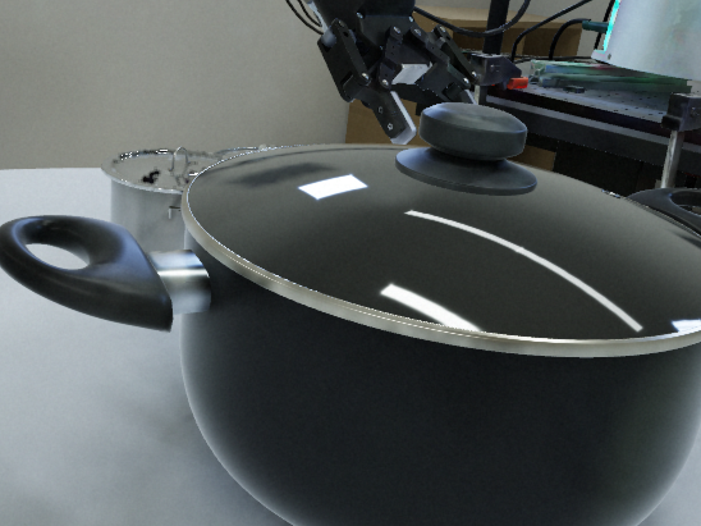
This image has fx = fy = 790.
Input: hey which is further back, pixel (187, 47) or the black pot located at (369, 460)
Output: pixel (187, 47)
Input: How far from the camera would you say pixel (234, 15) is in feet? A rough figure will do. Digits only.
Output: 8
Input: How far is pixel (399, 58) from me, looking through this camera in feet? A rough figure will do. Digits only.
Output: 2
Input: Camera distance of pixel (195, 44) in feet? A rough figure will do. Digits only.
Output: 7
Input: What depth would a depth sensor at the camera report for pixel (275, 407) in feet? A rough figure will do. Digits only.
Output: 1
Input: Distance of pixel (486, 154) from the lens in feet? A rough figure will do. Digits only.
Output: 1
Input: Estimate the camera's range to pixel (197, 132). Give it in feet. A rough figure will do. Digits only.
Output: 8
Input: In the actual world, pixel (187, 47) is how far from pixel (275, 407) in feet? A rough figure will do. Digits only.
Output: 7
